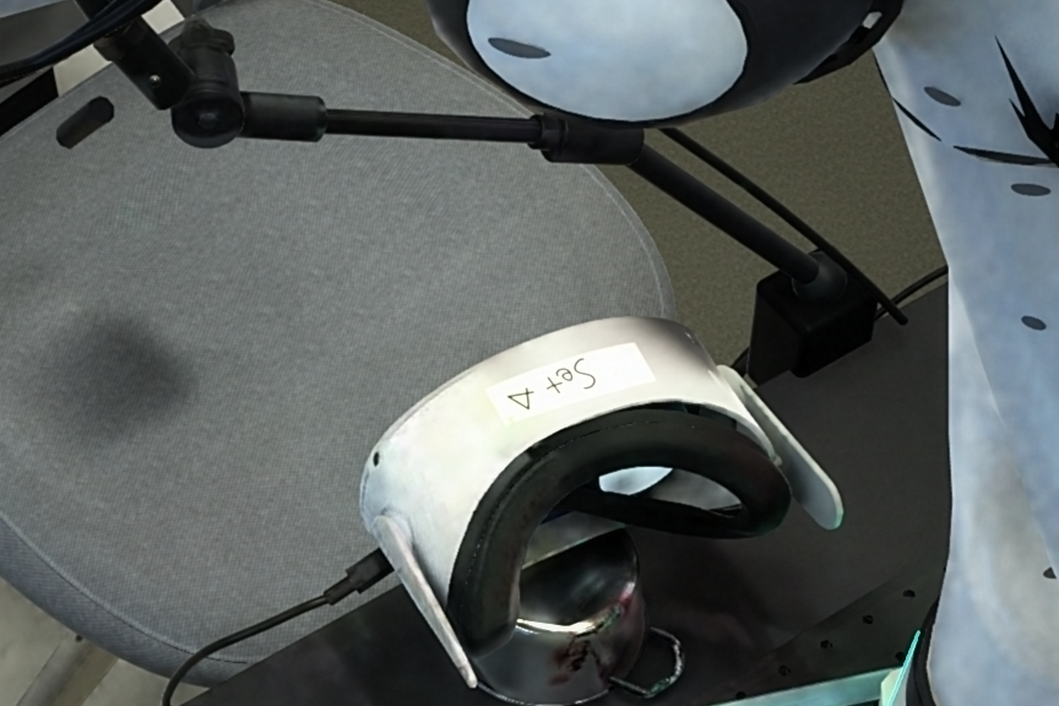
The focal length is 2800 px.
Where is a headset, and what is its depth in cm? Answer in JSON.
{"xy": [478, 514], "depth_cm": 120.8}
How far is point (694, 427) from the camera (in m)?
1.24
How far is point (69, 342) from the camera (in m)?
1.74
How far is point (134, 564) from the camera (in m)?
1.65
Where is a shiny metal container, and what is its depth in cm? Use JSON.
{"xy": [587, 592], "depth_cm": 129.9}
